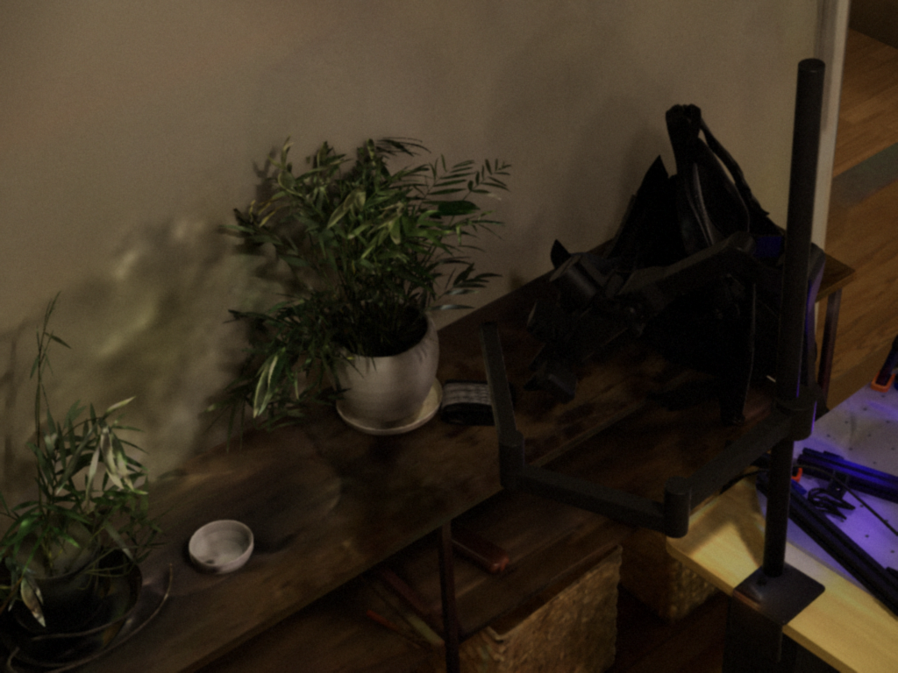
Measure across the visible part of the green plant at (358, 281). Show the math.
Real span ~ 41.1 cm
Edge pixels: (347, 406), (371, 138)
Span in pixels = sqrt((371 - 347)**2 + (406 - 138)**2) = 269 px
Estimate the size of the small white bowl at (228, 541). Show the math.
Real span ~ 9.3 cm
Edge pixels: (188, 546), (253, 546)
Span in pixels = 253 - 188 = 65 px
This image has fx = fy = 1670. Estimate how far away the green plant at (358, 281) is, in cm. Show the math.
Distance from the camera = focal length * real span / span in pixels = 1670 * 41.1 / 269 = 255.2 cm
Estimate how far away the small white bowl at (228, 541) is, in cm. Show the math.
Distance from the camera = focal length * real span / span in pixels = 1670 * 9.3 / 65 = 238.9 cm
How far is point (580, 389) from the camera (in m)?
2.661
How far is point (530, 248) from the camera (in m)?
2.887
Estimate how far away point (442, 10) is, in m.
2.491
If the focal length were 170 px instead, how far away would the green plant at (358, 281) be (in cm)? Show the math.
Distance from the camera = focal length * real span / span in pixels = 170 * 41.1 / 269 = 26.0 cm
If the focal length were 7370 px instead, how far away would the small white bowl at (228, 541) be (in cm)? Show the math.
Distance from the camera = focal length * real span / span in pixels = 7370 * 9.3 / 65 = 1054.5 cm
